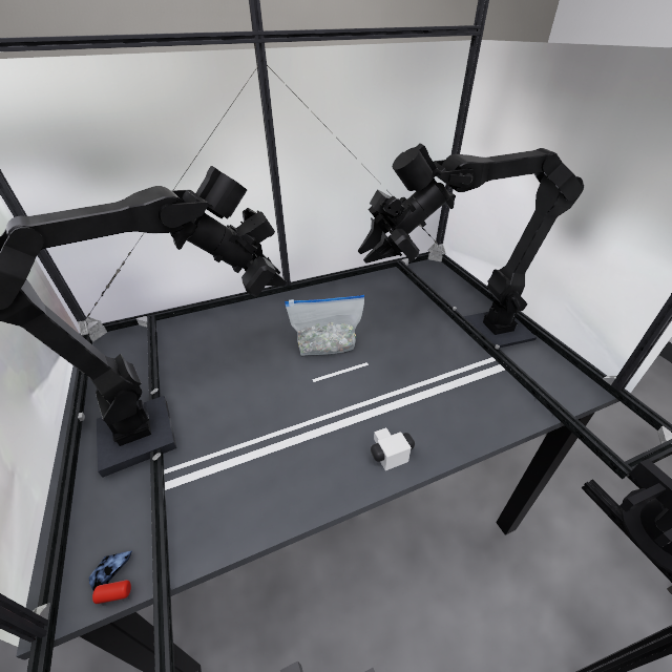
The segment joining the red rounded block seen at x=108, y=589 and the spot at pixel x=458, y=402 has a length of 726 millimetres.
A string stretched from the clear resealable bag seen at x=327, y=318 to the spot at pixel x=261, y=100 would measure 541 millimetres.
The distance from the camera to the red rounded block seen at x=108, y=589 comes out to 564 millimetres.
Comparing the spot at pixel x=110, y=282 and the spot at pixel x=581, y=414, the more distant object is the spot at pixel x=110, y=282.
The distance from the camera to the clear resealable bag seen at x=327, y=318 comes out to 934 millimetres.
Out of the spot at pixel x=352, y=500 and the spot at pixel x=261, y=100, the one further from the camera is the spot at pixel x=261, y=100.
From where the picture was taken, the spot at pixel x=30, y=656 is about 508 millimetres away.
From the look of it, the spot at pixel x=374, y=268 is 1304 millimetres from the camera.
